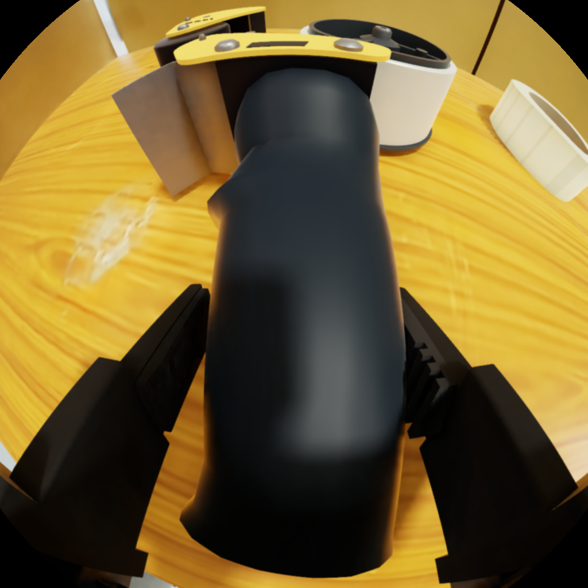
### depth from camera for the white tape roll at pixel (510, 121)
Report lengths in centimeters. No need to be exact.
Its depth is about 11 centimetres.

### Let me know the depth of the point at (225, 163). Report lengths in centimeters. No need to be exact.
10 centimetres.

### How far is the point at (299, 409) from where the picture was taken in centimeters? No need to be exact.
Depth: 4 centimetres.

### how far apart the white tape roll at pixel (510, 121) and the point at (344, 441)
Report lengths in centimeters. No need to be exact.
Around 25 centimetres, point to point.

### Depth estimate for the point at (249, 422), please. Report lengths in centimeters. No need to be exact.
Approximately 4 centimetres.

### What's the depth of the point at (344, 441) in this frame in centimeters? No need to be exact.
It's roughly 3 centimetres from the lens.

### Measured from the camera, is the point at (382, 534) farther than the point at (180, 306)?
nope

